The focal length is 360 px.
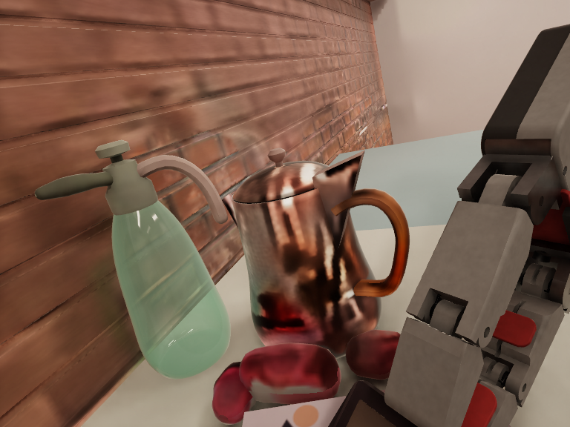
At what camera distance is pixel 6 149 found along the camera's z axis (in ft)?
1.200

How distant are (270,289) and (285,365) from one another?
0.261 feet

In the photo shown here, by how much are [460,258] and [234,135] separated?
24.35 inches

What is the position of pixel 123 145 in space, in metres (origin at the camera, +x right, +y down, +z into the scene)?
(-0.165, -0.070, 0.370)

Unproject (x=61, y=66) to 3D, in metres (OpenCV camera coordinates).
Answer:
(-0.264, -0.175, 0.428)

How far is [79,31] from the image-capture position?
0.453 meters

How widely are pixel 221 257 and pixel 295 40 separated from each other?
0.793 meters

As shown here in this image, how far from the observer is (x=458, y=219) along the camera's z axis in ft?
0.674

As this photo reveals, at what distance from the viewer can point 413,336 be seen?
192 mm

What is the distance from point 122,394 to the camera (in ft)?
1.393

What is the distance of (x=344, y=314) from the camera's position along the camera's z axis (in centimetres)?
37.5

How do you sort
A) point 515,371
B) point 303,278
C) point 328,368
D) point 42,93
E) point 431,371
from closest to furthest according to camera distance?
point 431,371 → point 515,371 → point 328,368 → point 303,278 → point 42,93

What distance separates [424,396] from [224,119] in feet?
2.100

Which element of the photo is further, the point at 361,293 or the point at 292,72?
the point at 292,72

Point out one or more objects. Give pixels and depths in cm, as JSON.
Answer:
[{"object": "shiny copper-coloured jug", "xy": [283, 236], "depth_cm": 35.4}, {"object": "clear green spray bottle", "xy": [168, 285], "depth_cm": 38.4}]

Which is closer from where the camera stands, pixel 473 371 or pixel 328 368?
pixel 473 371

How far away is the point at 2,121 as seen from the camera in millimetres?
366

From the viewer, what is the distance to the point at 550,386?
0.991 feet
